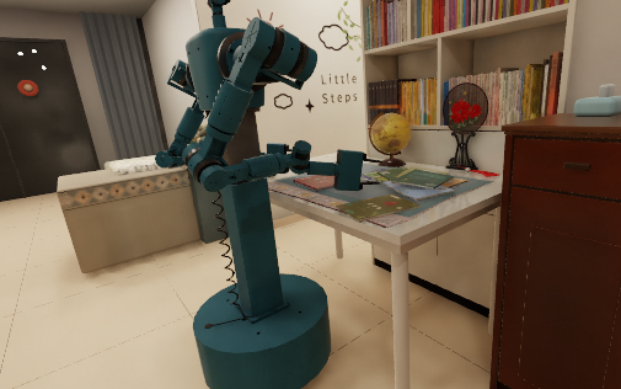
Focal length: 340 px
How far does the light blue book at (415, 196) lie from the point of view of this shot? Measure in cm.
115cm
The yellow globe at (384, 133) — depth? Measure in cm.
166cm
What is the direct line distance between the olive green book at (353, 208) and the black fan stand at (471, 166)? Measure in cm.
72cm
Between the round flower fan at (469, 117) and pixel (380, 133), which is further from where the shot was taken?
pixel (380, 133)
